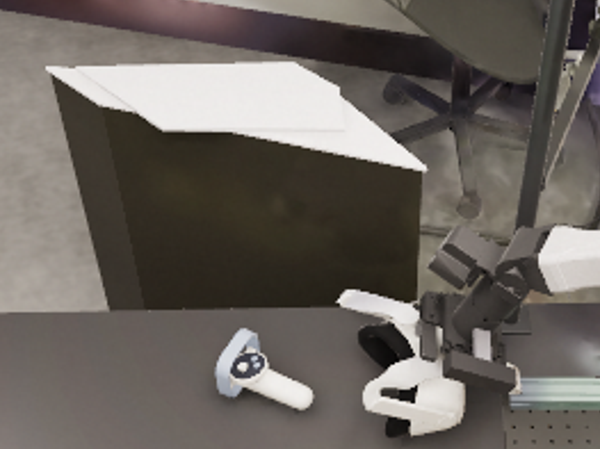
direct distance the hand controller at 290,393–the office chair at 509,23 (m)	1.47
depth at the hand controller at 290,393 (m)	1.59
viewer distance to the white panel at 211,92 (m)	2.17
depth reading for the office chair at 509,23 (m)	2.76
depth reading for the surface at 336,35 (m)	3.38
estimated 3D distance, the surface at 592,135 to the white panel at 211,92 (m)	1.41
